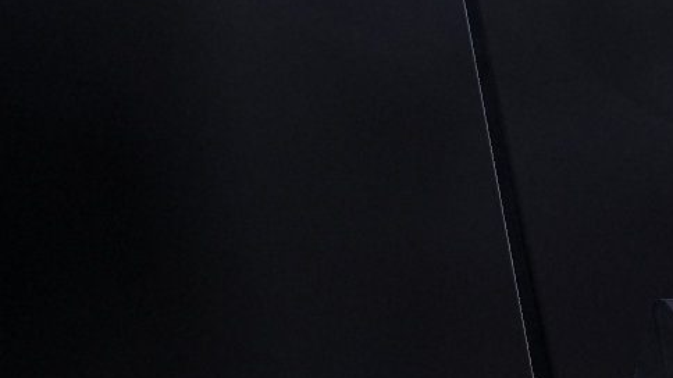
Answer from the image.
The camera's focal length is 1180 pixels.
Next: point (x=352, y=104) or point (x=552, y=293), which is closer to the camera? -> point (x=552, y=293)
What depth does the camera see point (x=428, y=339) at, in cm? -> roughly 40.5 centimeters
Q: distance between point (x=494, y=318) and point (x=352, y=104), in cm? -> roughly 13.9 centimeters
